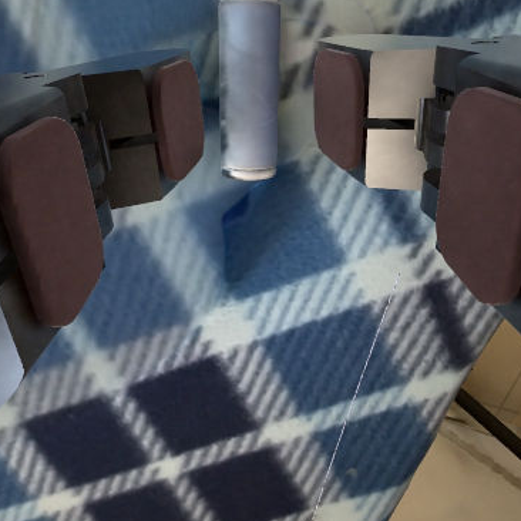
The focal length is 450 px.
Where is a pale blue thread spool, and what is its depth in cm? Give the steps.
Position in the image: (248, 61)
Edges: (219, 83), (279, 83)
Size in the image = 279 - 219 = 60 px
Physical size ≈ 2.0 cm
Distance = focal length · physical size / size in the image = 450 · 2.0 / 60 = 15.0 cm
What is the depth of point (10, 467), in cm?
22.7
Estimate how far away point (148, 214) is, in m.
0.186
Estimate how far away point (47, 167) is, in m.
0.064
